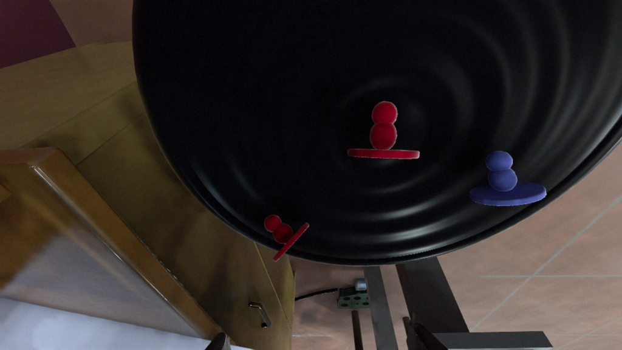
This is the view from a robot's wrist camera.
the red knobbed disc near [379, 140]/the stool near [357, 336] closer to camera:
the red knobbed disc
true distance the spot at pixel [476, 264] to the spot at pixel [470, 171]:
84.6 centimeters
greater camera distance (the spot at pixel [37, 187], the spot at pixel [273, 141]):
the spot at pixel [273, 141]
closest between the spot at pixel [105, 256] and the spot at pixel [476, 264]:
the spot at pixel [105, 256]
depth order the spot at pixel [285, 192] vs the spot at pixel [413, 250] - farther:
the spot at pixel [413, 250]
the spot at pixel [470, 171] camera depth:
18.8 centimeters
